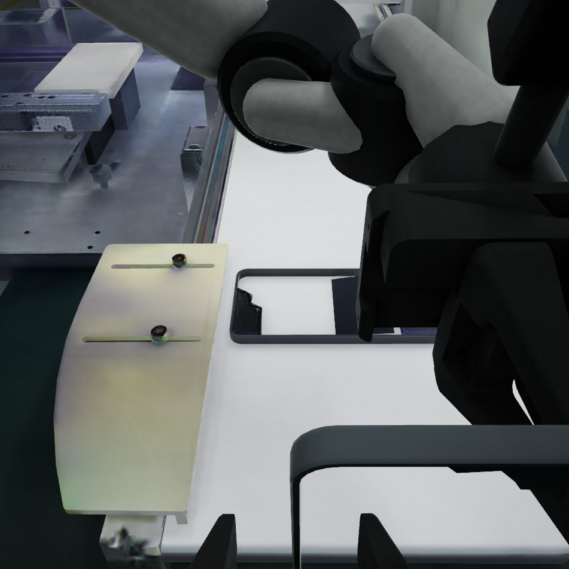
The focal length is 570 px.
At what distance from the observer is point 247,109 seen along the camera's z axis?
0.263m

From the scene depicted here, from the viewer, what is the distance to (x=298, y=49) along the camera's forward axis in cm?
25.5

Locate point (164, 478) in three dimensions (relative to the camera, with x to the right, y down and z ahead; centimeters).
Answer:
(-6.3, 10.1, 29.5)

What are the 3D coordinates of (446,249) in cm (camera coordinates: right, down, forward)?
(4.6, -1.0, 16.0)

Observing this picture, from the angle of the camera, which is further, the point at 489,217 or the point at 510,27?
the point at 489,217

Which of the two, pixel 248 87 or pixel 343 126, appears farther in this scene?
pixel 248 87

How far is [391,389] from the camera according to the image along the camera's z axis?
35.8 centimetres

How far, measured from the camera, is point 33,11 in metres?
1.020

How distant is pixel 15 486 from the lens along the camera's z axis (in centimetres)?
42.5

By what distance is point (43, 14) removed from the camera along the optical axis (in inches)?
39.50

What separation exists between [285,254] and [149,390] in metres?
0.177

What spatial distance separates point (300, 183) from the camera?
1.846 feet

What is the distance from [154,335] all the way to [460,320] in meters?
0.239

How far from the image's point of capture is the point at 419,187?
0.577 ft

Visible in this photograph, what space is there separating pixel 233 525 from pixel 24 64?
2.720ft

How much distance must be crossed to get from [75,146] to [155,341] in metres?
0.394

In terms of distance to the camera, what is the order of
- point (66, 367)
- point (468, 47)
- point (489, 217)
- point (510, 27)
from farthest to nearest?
1. point (468, 47)
2. point (66, 367)
3. point (489, 217)
4. point (510, 27)

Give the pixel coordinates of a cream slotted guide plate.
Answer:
(157, 399)
